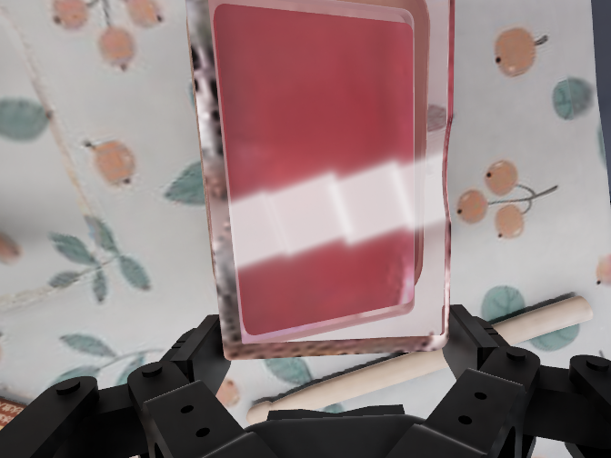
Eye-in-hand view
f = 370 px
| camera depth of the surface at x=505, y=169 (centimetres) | 21.3 |
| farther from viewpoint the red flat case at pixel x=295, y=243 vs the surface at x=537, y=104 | surface at x=537, y=104 |
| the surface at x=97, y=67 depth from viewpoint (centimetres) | 21.8 |
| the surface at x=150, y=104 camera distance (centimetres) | 22.0 |
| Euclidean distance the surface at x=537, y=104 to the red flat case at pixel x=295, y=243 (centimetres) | 17.8 |
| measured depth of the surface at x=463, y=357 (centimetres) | 11.6 |
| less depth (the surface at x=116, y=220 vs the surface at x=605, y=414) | surface at x=605, y=414 |
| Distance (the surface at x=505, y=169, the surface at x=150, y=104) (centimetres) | 21.5 |
